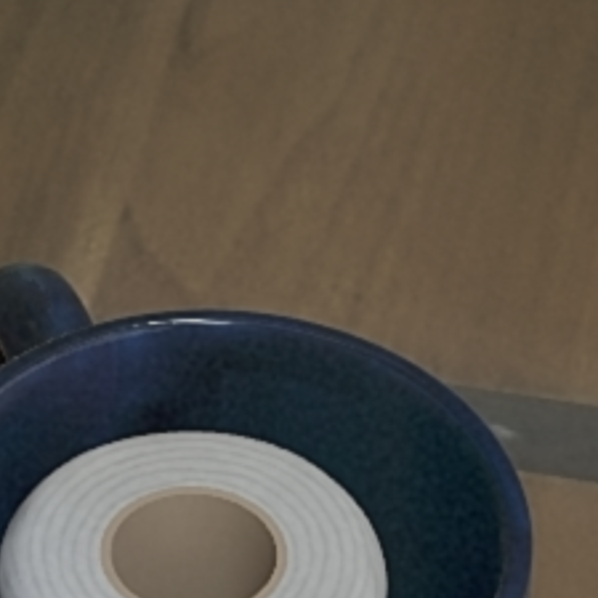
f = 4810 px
distance from camera to the surface at (232,540), in m? Just the number.
Answer: 0.640
how far away is the surface at (586,131) from the camera in this shot
Report lengths in m. Just the number.
Answer: 0.851
So how far away from us is the surface at (325,46) in this picture, in m? Just the number.
Answer: 0.865
What distance separates the surface at (493,487) from the camera, in m? Just the number.
Answer: 0.637
